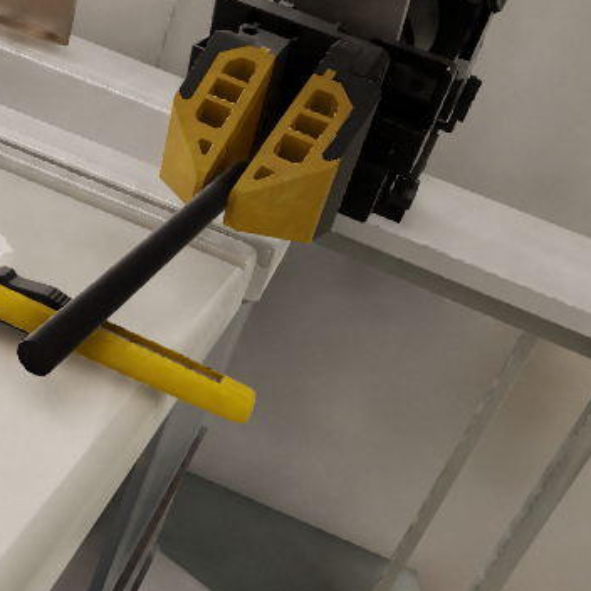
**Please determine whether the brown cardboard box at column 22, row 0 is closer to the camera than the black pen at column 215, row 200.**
no

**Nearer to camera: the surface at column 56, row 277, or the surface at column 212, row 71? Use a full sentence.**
Between the surface at column 56, row 277 and the surface at column 212, row 71, the one that comes first in depth is the surface at column 56, row 277.

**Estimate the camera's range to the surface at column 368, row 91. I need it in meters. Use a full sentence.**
In camera coordinates, the surface at column 368, row 91 has a depth of 0.30 m.

